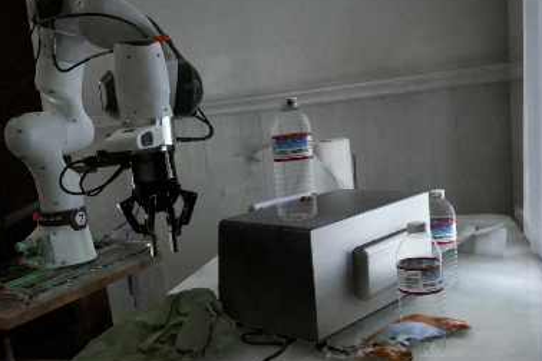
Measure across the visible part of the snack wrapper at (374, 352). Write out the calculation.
Physical size ≈ 13.1 cm
Edge pixels: (324, 347), (412, 357)
Apparent size = sqrt((412 - 324)^2 + (357 - 347)^2) = 89 px
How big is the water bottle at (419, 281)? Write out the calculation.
Physical size ≈ 17.6 cm
Edge pixels: (417, 233), (423, 353)
Apparent size = sqrt((423 - 417)^2 + (353 - 233)^2) = 120 px
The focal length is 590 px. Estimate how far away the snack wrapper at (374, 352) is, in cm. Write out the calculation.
Depth = focal length * physical size / apparent size = 590 * 13.1 / 89 = 86.8 cm
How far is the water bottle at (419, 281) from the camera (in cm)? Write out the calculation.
Depth = focal length * physical size / apparent size = 590 * 17.6 / 120 = 86.5 cm
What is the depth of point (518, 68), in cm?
193.3
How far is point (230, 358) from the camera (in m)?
0.939
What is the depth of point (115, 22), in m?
1.131
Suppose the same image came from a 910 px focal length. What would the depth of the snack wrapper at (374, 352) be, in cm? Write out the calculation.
Depth = focal length * physical size / apparent size = 910 * 13.1 / 89 = 133.9 cm
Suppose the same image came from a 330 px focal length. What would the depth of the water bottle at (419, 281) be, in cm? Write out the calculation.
Depth = focal length * physical size / apparent size = 330 * 17.6 / 120 = 48.4 cm
